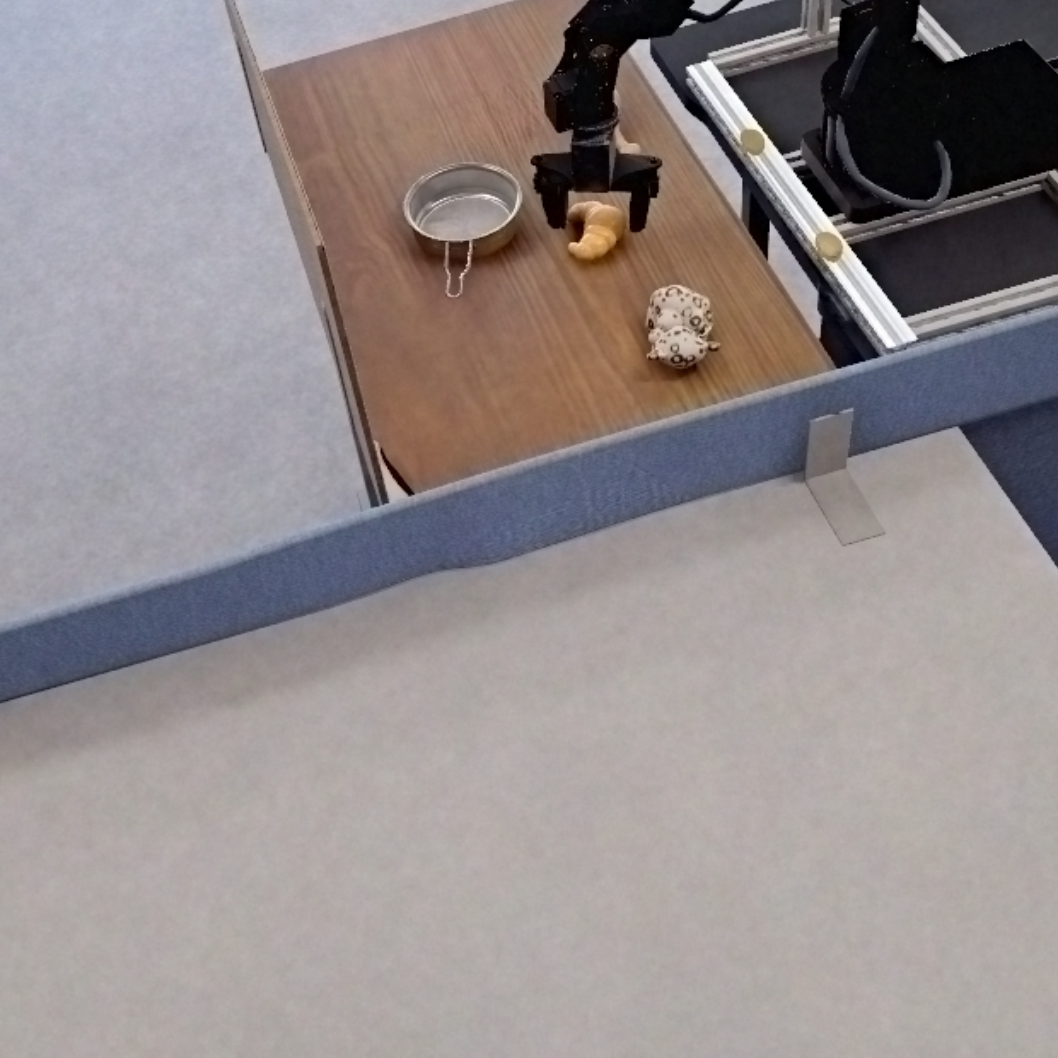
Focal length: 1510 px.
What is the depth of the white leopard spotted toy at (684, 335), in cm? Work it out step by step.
Actual size: about 6.5 cm
Endpoints: (684, 286), (684, 368)
Apparent size = 368 - 286 = 82 px
Distance from the camera = focal length * actual size / apparent size = 1510 * 6.5 / 82 = 119.7 cm
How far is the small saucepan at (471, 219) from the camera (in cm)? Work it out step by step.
Actual size: about 9.4 cm
Endpoints: (421, 247), (521, 193)
Apparent size = sqrt((521 - 421)^2 + (247 - 193)^2) = 114 px
Distance from the camera = focal length * actual size / apparent size = 1510 * 9.4 / 114 = 124.5 cm
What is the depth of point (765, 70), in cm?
145.2
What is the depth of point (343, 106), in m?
1.435
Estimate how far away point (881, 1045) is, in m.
0.789
